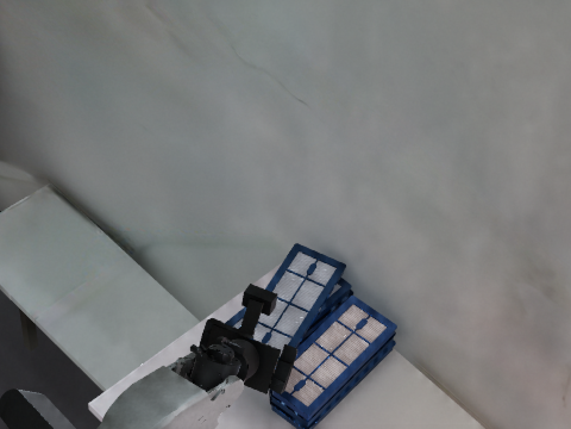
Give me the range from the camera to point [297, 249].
about 9.0 ft

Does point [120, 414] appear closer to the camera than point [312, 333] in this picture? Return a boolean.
true

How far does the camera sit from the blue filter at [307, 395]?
about 8.6 ft

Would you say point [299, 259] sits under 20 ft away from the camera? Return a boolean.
true

